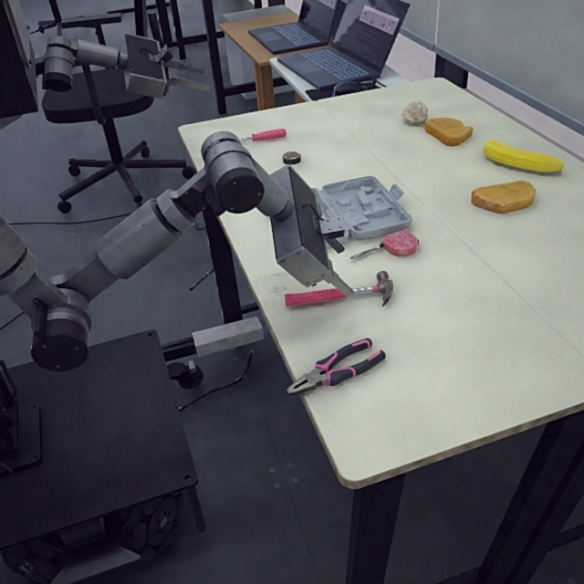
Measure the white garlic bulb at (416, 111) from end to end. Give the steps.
Real size: about 6.0 cm
Edge pixels: (406, 105), (426, 118)
Size in the image = sqrt((426 - 406)^2 + (118 - 105)^2) = 24 px
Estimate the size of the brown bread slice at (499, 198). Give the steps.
Real size: about 12.3 cm
Edge pixels: (471, 203), (535, 193)
Size in the image = sqrt((535 - 471)^2 + (203 - 193)^2) = 65 px
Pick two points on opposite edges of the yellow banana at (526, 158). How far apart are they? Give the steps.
Real size: about 17.0 cm
Edge pixels: (483, 146), (560, 169)
Size in the image = sqrt((560 - 483)^2 + (169 - 146)^2) = 80 px
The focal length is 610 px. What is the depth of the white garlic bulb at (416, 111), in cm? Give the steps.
Depth = focal length * real size / size in the image = 610 * 6.0 / 24 = 152.5 cm
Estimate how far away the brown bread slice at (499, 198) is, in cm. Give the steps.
Depth = focal length * real size / size in the image = 610 * 12.3 / 65 = 115.4 cm
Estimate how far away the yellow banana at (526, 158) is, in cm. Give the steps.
Depth = focal length * real size / size in the image = 610 * 17.0 / 80 = 129.6 cm
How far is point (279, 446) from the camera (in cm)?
168.2
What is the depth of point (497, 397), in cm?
83.0
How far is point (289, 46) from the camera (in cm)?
252.6
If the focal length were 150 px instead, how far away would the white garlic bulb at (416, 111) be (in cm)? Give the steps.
Depth = focal length * real size / size in the image = 150 * 6.0 / 24 = 37.5 cm
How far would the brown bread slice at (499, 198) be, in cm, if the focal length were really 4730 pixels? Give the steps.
Depth = focal length * real size / size in the image = 4730 * 12.3 / 65 = 895.1 cm
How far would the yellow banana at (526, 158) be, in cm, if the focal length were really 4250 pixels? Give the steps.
Depth = focal length * real size / size in the image = 4250 * 17.0 / 80 = 903.1 cm
